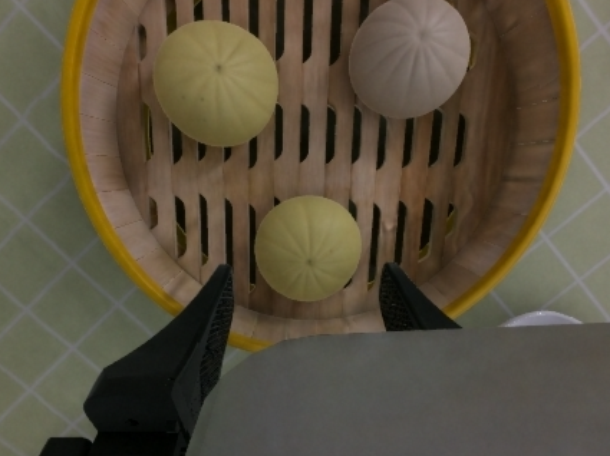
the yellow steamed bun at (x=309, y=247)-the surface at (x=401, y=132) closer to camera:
the yellow steamed bun at (x=309, y=247)
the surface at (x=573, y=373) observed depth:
2.4 centimeters
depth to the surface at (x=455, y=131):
17.9 centimeters
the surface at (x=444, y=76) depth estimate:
14.4 centimeters
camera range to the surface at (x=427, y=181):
18.4 centimeters
